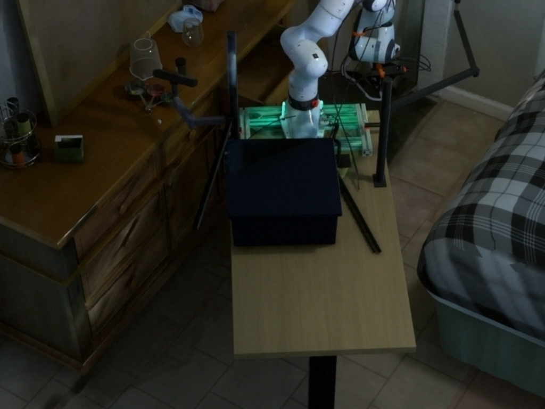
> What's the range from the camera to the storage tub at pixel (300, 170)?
14.5 feet
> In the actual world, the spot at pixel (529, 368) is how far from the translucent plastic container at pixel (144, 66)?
6.4 feet
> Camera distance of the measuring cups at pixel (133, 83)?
16.0 feet
